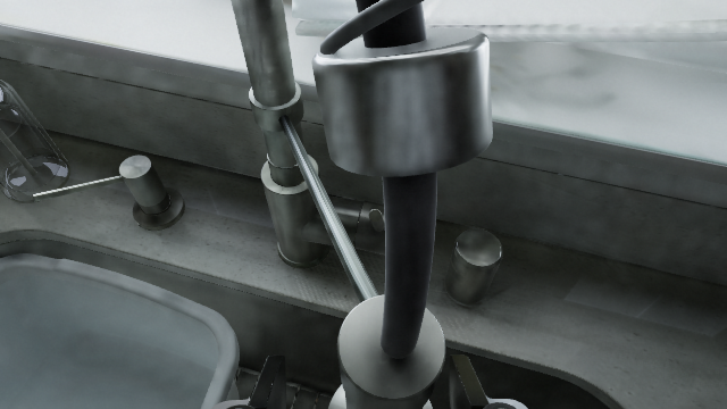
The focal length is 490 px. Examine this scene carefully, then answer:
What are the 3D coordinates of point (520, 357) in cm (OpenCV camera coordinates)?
(13.8, 13.4, 43.3)

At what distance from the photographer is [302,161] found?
0.873 feet

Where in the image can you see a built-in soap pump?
(153,191)

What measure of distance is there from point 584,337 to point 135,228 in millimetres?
449

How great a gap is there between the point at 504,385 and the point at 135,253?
1.276 feet

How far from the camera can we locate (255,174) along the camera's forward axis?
0.55 m

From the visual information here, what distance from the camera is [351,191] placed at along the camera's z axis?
0.52 metres

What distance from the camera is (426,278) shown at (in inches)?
4.17

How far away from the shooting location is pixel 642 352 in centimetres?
43.6

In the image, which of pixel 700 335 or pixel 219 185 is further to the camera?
pixel 219 185

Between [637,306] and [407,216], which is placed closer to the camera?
[407,216]

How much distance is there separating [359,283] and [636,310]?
38.8 centimetres

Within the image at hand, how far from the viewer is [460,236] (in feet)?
1.40

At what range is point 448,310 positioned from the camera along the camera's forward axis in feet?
1.51

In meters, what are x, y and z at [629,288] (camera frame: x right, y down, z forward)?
(0.255, 0.080, 0.473)

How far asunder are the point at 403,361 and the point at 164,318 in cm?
45.6

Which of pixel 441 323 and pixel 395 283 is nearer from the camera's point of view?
pixel 395 283

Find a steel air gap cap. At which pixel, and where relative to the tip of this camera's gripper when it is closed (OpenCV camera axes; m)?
(467, 266), offset (0.085, -0.015, 0.216)

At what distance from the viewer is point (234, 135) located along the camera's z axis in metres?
0.50
